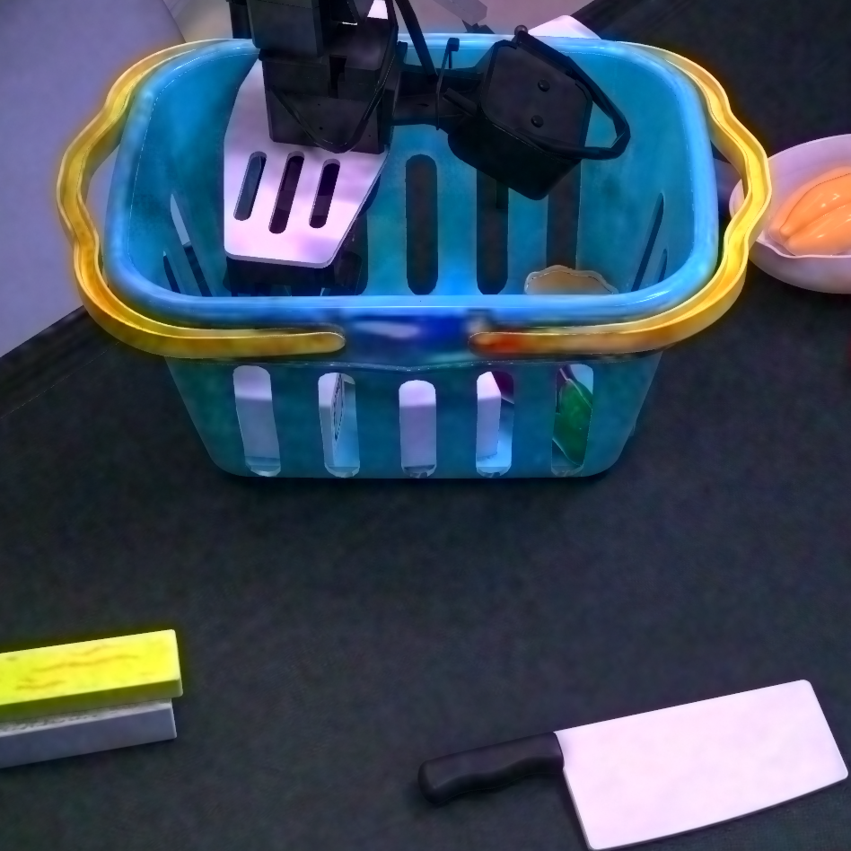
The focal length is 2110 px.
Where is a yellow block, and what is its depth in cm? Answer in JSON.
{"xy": [35, 686], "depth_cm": 79.3}
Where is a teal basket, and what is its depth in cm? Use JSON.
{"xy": [542, 336], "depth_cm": 79.4}
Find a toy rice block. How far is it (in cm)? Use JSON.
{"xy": [67, 742], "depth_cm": 80.4}
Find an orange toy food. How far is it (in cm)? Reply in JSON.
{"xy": [835, 205], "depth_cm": 99.5}
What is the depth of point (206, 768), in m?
0.807
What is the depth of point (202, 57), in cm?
91.1
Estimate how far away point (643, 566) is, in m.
0.876
